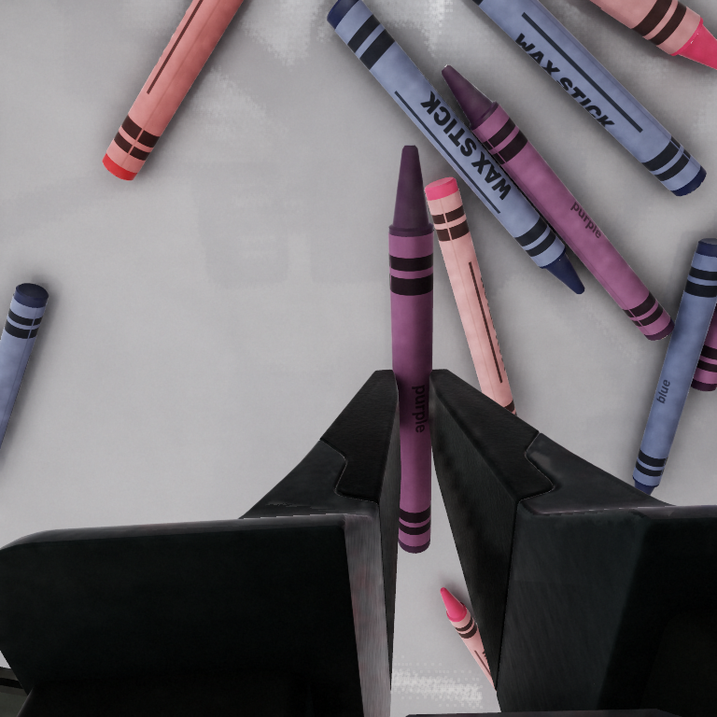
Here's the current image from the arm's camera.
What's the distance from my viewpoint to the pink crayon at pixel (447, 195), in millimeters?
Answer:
Maybe 127 mm.
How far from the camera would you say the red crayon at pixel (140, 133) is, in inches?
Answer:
Estimated at 4.8 in.
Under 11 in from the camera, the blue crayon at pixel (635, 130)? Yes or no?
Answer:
Yes.
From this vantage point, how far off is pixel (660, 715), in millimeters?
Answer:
It's 26 mm away.
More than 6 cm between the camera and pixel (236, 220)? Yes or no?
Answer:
Yes.
